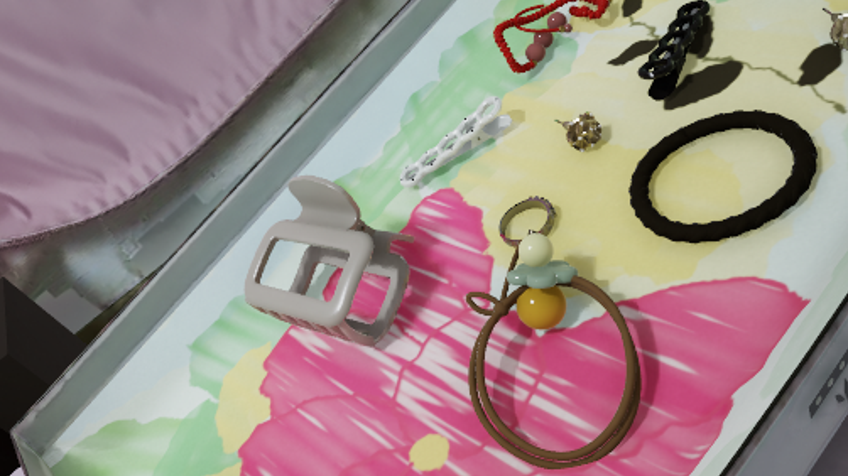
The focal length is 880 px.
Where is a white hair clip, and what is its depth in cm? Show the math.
Location: (487, 130)
Edges: (400, 177), (501, 110)
Span in pixels = √((501 - 400)² + (177 - 110)²) = 121 px
Physical span ≈ 5.3 cm
Distance from the camera = focal length × physical span / span in pixels = 880 × 5.3 / 121 = 38.5 cm
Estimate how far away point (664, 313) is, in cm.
27.2
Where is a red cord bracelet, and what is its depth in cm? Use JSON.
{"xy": [544, 34], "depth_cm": 39.2}
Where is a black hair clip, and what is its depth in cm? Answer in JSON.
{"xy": [690, 24], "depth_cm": 35.1}
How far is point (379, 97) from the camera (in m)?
0.421
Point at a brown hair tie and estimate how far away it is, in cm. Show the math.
Location: (538, 309)
Edges: (474, 292), (623, 436)
Span in pixels = √((623 - 474)² + (436 - 292)²) = 207 px
Physical span ≈ 6.7 cm
Distance from the camera = focal length × physical span / span in pixels = 880 × 6.7 / 207 = 28.5 cm
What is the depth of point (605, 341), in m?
0.277
